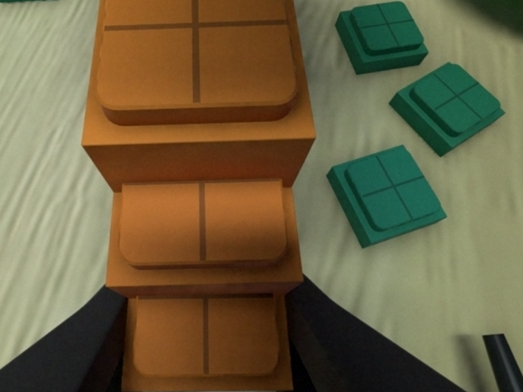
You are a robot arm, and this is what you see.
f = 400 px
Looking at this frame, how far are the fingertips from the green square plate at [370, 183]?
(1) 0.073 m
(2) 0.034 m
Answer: (1)
